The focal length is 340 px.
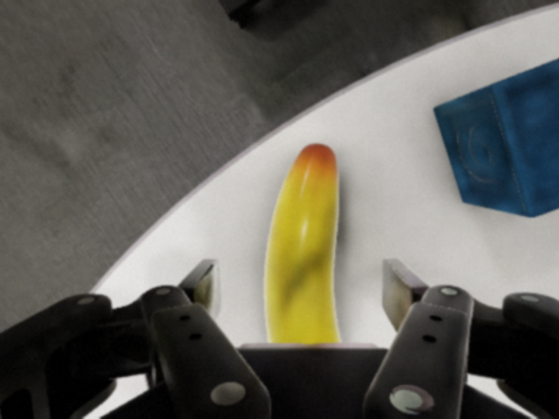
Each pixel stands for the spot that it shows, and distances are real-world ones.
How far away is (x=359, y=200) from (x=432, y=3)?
0.910 meters

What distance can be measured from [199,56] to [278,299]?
2.859 feet

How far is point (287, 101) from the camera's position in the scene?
2.931 ft

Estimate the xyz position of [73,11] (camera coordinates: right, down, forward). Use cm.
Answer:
(-52.1, -50.3, 88.1)

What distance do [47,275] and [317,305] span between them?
106.3 cm

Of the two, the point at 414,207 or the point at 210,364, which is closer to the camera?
the point at 210,364

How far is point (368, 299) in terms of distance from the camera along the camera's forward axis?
0.191 metres

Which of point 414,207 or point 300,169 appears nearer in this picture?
point 300,169

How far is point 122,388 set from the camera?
0.665 feet

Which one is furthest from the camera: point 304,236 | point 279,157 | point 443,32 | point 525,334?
point 443,32

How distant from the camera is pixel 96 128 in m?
0.918

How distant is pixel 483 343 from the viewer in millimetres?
88

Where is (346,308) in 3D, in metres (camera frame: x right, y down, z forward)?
(0.038, 0.056, 0.192)

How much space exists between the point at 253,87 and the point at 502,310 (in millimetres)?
879

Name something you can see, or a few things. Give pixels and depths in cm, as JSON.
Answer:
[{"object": "yellow banana", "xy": [306, 186], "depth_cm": 15.6}, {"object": "blue cube", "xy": [534, 168], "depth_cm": 13.0}]

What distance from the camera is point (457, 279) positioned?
188mm

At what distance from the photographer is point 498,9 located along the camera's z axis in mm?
849

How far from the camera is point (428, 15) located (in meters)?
0.856
